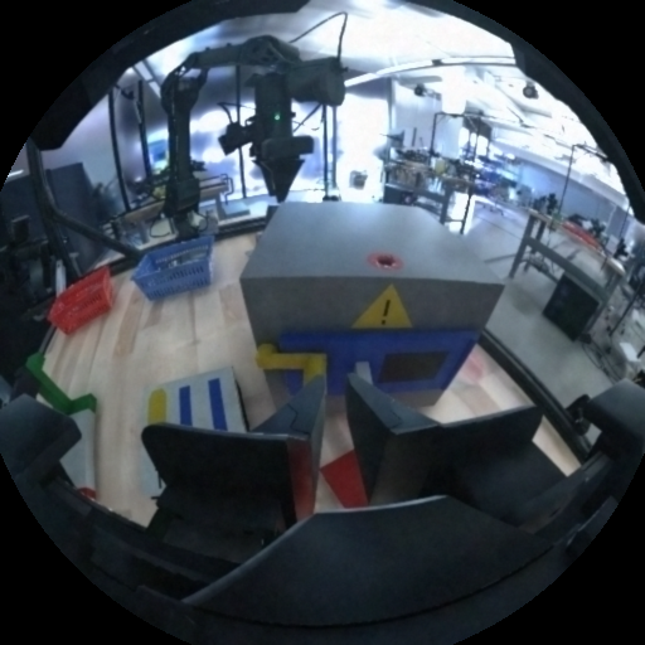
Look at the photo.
The range from the camera to the red basket at pixel <59, 324> is 10 inches.
In this photo, of the spot at <397, 291> and the blue basket at pixel <207, 267>, the more distant one is the blue basket at pixel <207, 267>.
The photo places the spot at <334, 263> at a depth of 5 inches.
Between the spot at <135, 437> and the spot at <248, 345>, the greater distance from the camera belongs to the spot at <248, 345>.
By my estimate, the spot at <88, 425> is 6 inches from the camera.
